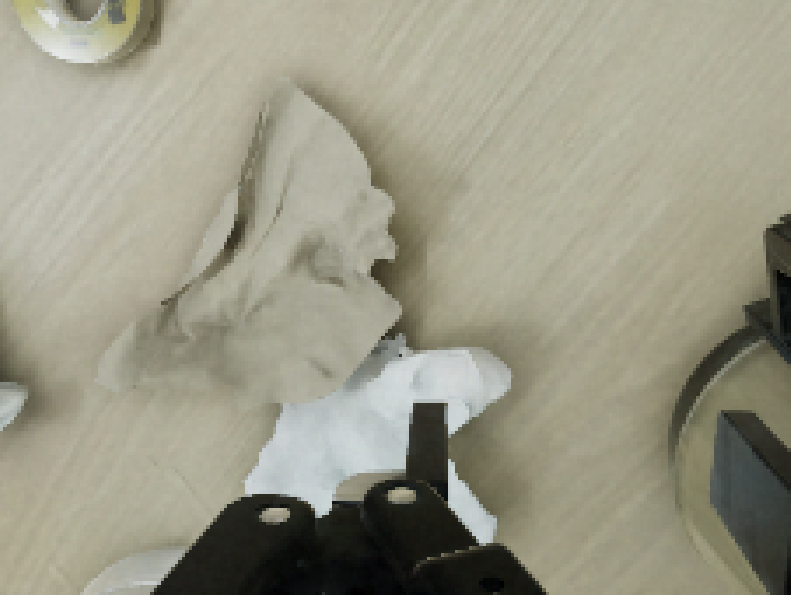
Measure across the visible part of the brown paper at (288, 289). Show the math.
Physical span ≈ 8.8 cm
Edge pixels: (206, 238), (374, 343)
Span in the image = √((374 − 206)² + (343 − 238)²) = 198 px
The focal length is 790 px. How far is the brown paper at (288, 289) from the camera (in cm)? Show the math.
Distance = focal length × physical span / span in the image = 790 × 8.8 / 198 = 35.1 cm
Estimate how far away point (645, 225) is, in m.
0.352
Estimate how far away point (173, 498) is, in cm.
39.5
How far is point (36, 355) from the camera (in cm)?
38.2
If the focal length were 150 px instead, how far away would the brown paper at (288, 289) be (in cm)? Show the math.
Distance = focal length × physical span / span in the image = 150 × 8.8 / 198 = 6.7 cm
